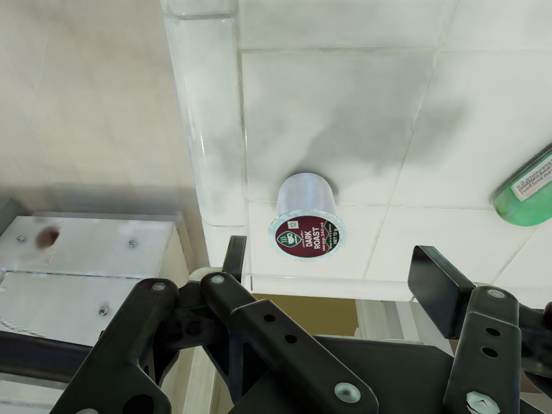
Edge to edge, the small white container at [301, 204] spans 1.9 inches.
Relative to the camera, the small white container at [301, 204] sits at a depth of 8.4 inches.
